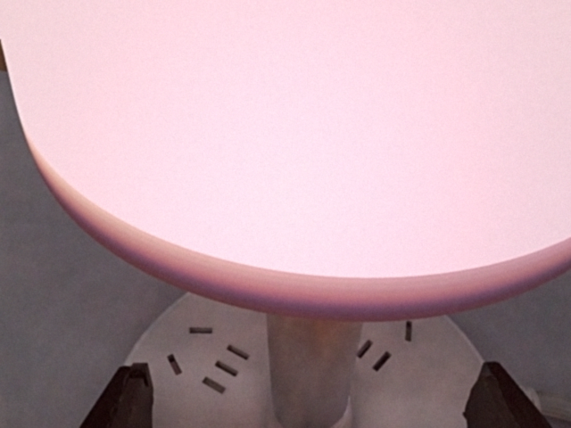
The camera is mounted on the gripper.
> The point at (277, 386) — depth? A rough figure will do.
approximately 15 centimetres
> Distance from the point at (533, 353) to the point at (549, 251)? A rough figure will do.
approximately 18 centimetres
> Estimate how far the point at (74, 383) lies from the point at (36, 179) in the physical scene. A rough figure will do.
approximately 11 centimetres
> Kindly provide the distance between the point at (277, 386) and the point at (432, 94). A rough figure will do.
approximately 12 centimetres
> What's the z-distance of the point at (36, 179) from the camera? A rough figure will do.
approximately 28 centimetres
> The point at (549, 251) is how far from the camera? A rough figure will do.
approximately 6 centimetres
